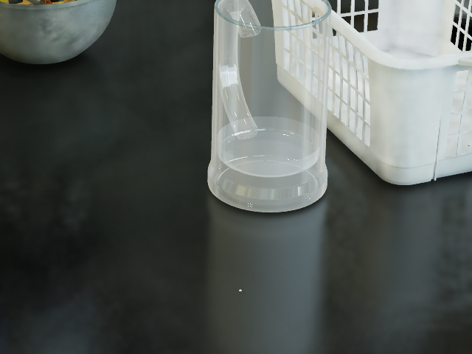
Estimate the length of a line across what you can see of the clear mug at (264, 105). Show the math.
True span ≈ 8.6 cm
Edge pixels: (212, 104), (327, 107)
Apparent span = √((327 − 212)² + (107 − 104)²) = 115 px
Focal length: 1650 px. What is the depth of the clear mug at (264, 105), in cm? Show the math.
Depth = focal length × true span ÷ apparent span = 1650 × 8.6 ÷ 115 = 123.4 cm
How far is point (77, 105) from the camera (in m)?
1.408
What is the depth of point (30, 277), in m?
1.158
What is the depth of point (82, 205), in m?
1.253
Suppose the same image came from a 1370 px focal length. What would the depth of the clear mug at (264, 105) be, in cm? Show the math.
Depth = focal length × true span ÷ apparent span = 1370 × 8.6 ÷ 115 = 102.5 cm
